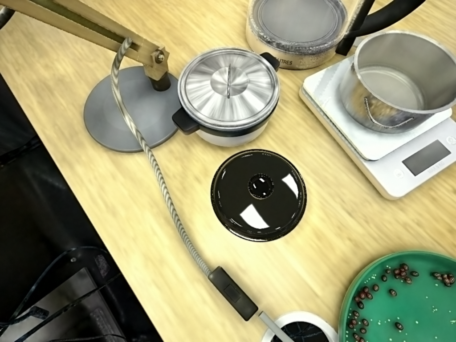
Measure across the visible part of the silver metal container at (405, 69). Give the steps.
Actual size ≈ 12.7 cm
Edges: (397, 29), (397, 133)
Size in pixels = 133 - 29 = 104 px
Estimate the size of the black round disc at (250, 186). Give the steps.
Actual size ≈ 11.9 cm
Edges: (224, 161), (293, 229)
Size in pixels = √((293 - 224)² + (229 - 161)²) = 97 px
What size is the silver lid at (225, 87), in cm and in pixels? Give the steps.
Actual size ≈ 11.7 cm
Edges: (180, 87), (278, 87)
Size in pixels = 278 - 180 = 98 px
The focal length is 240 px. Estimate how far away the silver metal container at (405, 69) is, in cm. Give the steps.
Depth = focal length · actual size / size in pixels = 240 · 12.7 / 104 = 29.3 cm
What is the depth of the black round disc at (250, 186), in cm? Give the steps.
Depth = focal length · actual size / size in pixels = 240 · 11.9 / 97 = 29.4 cm
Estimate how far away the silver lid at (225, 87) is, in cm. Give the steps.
Depth = focal length · actual size / size in pixels = 240 · 11.7 / 98 = 28.7 cm
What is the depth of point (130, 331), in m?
0.928
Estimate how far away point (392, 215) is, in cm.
29.1
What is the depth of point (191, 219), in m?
0.290
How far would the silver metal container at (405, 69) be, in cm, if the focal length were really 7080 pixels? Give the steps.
Depth = focal length · actual size / size in pixels = 7080 · 12.7 / 104 = 864.6 cm
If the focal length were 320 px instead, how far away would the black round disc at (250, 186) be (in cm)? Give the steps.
Depth = focal length · actual size / size in pixels = 320 · 11.9 / 97 = 39.3 cm
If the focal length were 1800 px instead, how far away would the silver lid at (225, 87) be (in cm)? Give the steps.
Depth = focal length · actual size / size in pixels = 1800 · 11.7 / 98 = 214.9 cm
